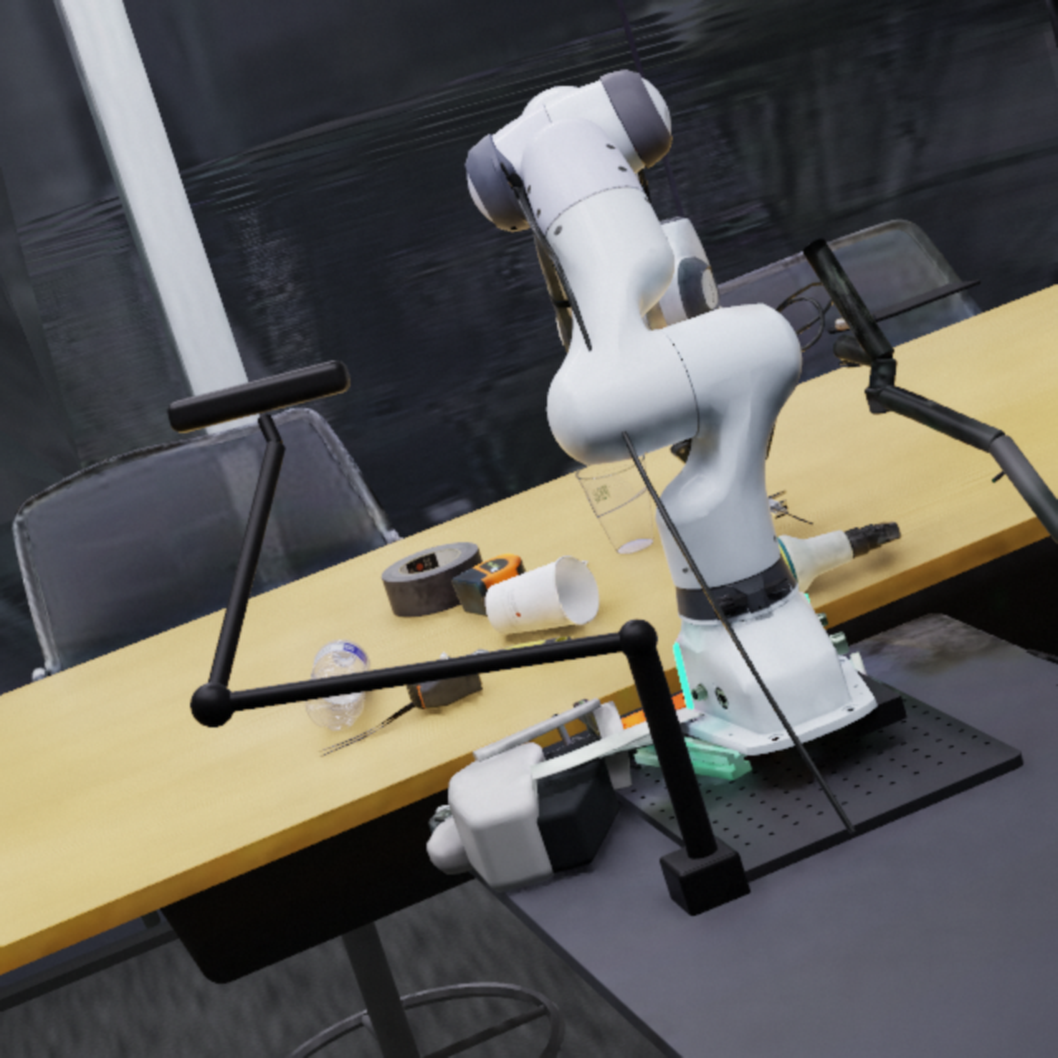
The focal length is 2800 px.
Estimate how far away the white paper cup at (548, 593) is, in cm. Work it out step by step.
Physical span ~ 13.2 cm
Edge pixels: (486, 601), (598, 587)
Apparent span = sqrt((598 - 486)**2 + (601 - 587)**2) = 113 px
Depth = focal length * physical span / apparent span = 2800 * 13.2 / 113 = 327.1 cm
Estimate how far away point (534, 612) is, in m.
3.241
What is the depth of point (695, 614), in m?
2.729
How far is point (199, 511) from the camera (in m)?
3.879
